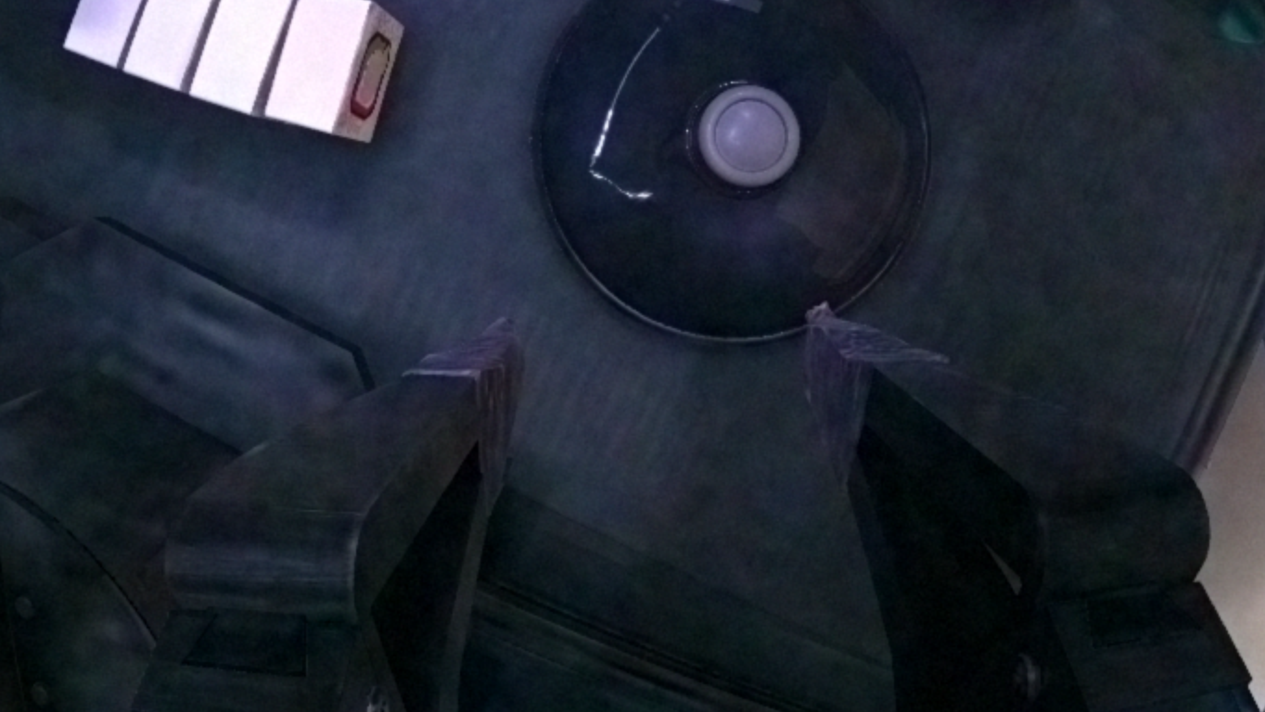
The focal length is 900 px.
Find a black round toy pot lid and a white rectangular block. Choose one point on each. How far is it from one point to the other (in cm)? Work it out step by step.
Black round toy pot lid: pixel (711, 95), depth: about 23.8 cm
White rectangular block: pixel (255, 32), depth: about 21.6 cm
Offset in the image plane: about 12.2 cm
Depth offset = 23.8 - 21.6 = 2.2 cm
Straight-line distance = sqrt(offset in the image plane^2 + depth offset^2) = sqrt(12.2^2 + 2.2^2) = 12.4 cm
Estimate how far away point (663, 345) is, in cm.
26.4
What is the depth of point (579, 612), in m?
0.27
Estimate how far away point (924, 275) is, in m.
0.26
